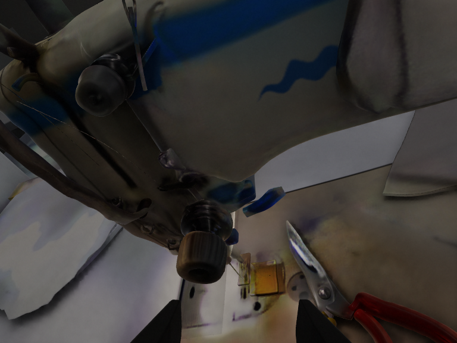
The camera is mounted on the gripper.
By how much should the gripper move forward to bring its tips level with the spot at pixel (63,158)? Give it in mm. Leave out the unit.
62
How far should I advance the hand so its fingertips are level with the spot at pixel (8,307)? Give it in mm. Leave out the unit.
208
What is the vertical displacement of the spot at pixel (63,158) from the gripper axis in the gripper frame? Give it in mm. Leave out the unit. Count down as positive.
-33
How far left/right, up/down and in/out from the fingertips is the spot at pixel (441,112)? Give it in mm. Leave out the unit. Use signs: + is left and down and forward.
[-188, -25, 229]
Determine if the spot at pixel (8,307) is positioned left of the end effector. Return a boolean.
True
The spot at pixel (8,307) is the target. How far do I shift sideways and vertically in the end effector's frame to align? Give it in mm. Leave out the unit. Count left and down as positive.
[265, 200]
